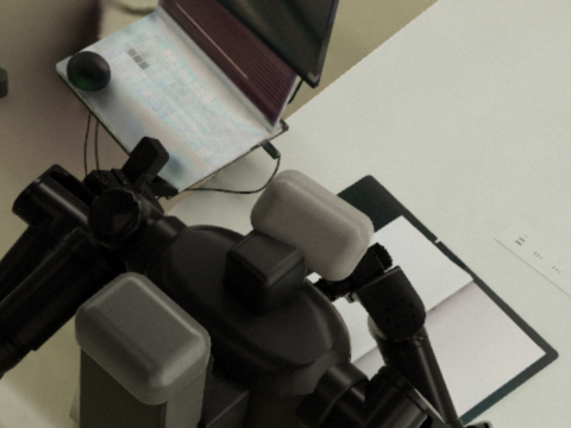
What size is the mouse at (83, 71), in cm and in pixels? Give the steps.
Physical span ≈ 7.9 cm
Opposite edges: (66, 71), (110, 71)
Span in pixels = 110 - 66 = 44 px
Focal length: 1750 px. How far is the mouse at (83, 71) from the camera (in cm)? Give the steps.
Depth = focal length * physical span / span in pixels = 1750 * 7.9 / 44 = 314.2 cm
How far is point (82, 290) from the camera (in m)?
2.427
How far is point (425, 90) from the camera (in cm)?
338.6
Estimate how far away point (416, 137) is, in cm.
331.4
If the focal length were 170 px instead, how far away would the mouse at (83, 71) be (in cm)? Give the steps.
Depth = focal length * physical span / span in pixels = 170 * 7.9 / 44 = 30.5 cm
